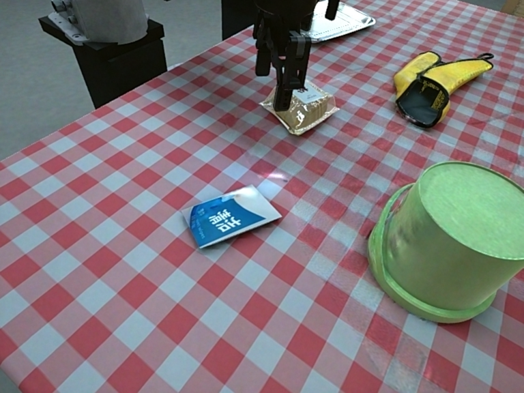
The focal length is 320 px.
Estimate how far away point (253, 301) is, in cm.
35.7
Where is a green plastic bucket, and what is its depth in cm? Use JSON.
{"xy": [447, 265], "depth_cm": 30.4}
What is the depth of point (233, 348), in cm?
32.4
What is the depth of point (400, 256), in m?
0.346
